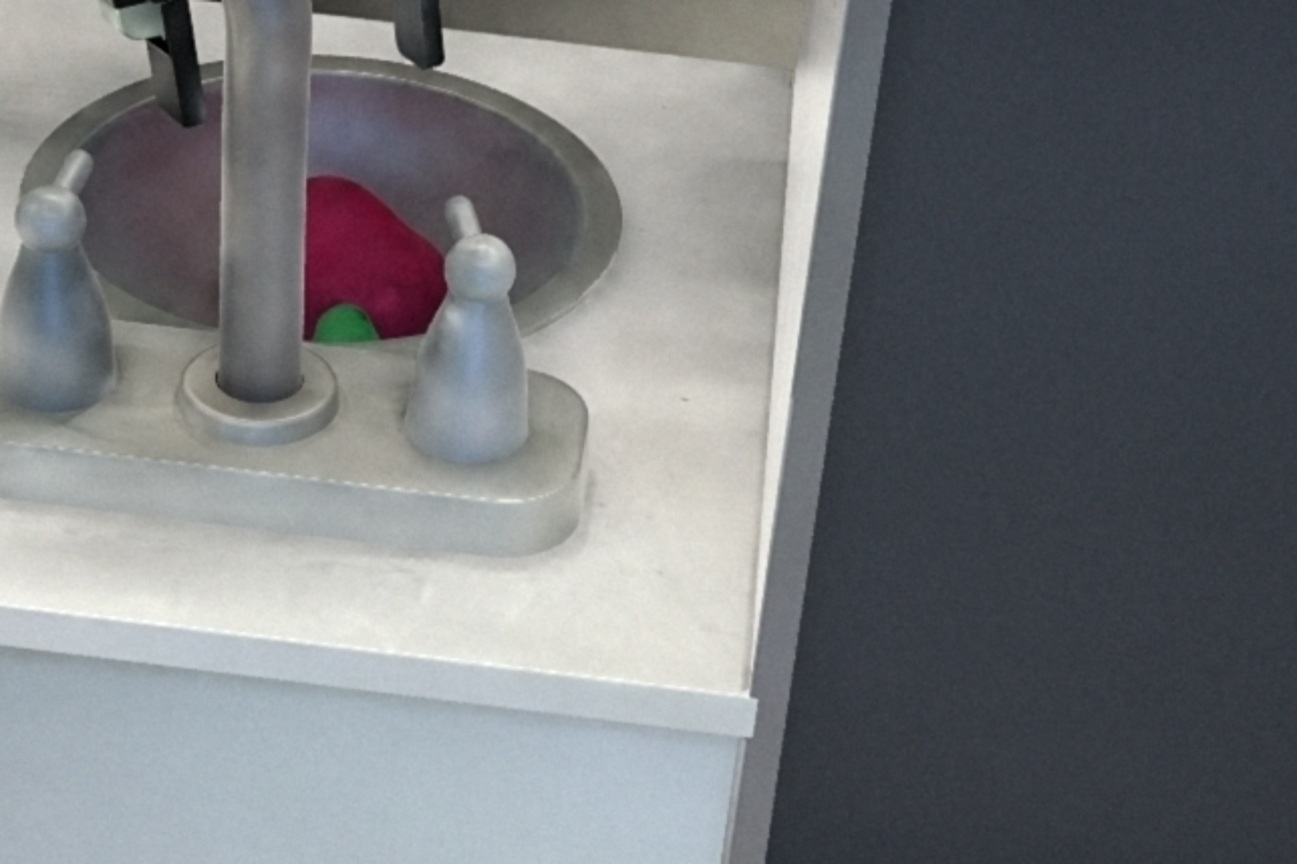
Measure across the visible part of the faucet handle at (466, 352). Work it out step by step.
True size ~ 6.4 cm
Edges: (466, 197), (466, 462)
Size in the image = 462 - 197 = 265 px
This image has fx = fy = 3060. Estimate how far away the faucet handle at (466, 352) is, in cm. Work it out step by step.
Depth = focal length * true size / size in the image = 3060 * 6.4 / 265 = 73.9 cm
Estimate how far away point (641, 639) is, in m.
0.697
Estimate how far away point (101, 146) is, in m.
0.865
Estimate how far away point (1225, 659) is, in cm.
68.0
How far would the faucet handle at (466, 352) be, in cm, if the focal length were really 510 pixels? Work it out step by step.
Depth = focal length * true size / size in the image = 510 * 6.4 / 265 = 12.3 cm
